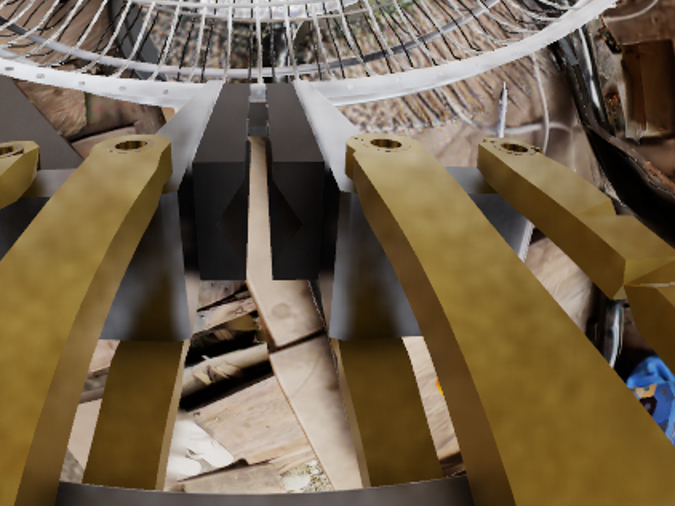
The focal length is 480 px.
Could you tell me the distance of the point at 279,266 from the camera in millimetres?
75

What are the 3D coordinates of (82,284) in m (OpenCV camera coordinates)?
(-0.016, 0.002, 0.027)

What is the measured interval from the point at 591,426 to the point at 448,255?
0.017 meters

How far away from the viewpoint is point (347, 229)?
0.190ft

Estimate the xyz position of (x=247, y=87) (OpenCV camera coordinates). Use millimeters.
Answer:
(-23, -43, 117)

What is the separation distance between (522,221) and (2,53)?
0.672 feet

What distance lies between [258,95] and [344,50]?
21.3cm

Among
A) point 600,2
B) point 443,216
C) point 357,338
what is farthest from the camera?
point 600,2

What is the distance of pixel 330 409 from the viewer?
0.402 meters

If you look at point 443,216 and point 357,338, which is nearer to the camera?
point 443,216

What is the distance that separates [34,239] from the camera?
32 millimetres

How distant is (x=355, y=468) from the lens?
0.437 m

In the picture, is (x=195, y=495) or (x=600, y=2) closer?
(x=195, y=495)

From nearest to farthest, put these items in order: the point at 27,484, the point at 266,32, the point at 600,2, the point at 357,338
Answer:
the point at 27,484 → the point at 357,338 → the point at 600,2 → the point at 266,32

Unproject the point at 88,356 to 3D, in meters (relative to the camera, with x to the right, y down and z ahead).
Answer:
(-0.015, 0.007, 0.027)

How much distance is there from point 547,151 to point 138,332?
0.400m

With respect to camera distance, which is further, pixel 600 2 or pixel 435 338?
pixel 600 2

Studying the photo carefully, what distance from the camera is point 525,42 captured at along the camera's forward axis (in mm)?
140

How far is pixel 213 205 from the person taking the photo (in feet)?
0.224

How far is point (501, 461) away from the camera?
0.019 metres

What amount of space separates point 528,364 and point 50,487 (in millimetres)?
25

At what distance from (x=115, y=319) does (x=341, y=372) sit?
0.103 feet

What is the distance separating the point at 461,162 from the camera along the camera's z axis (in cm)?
36.9
